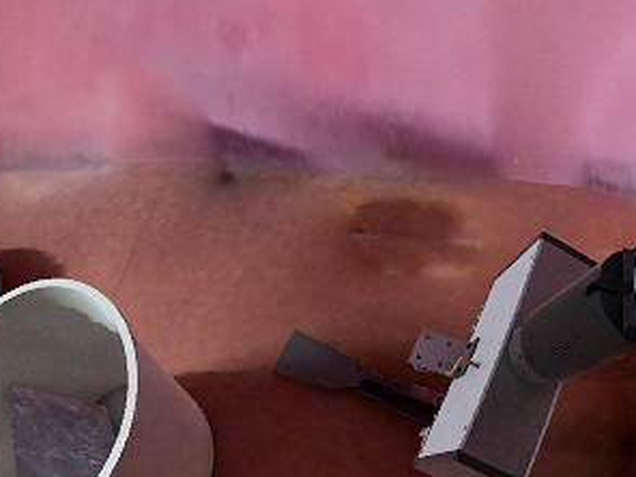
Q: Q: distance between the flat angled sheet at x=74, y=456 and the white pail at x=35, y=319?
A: approx. 5.5 in
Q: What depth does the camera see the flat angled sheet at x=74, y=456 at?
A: approx. 18.7 in
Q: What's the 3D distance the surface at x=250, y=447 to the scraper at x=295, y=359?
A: approx. 3.9 in
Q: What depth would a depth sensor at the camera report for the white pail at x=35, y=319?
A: approx. 18.0 in
